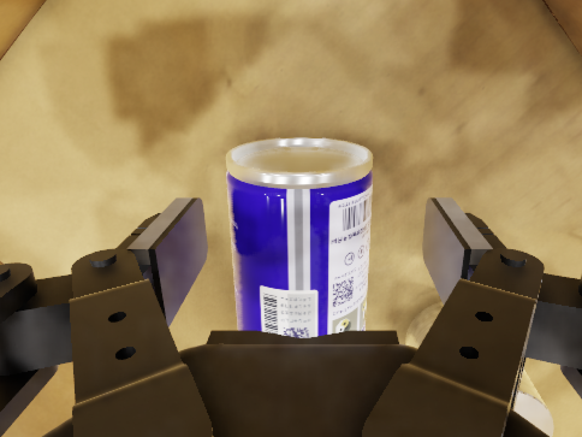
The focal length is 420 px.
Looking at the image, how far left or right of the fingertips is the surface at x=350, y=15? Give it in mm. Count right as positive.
+12

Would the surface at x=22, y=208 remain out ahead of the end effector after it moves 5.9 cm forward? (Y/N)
N

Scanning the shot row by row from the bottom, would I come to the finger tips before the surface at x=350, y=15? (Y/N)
Y

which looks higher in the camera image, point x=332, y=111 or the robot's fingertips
point x=332, y=111

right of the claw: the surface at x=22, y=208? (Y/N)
N

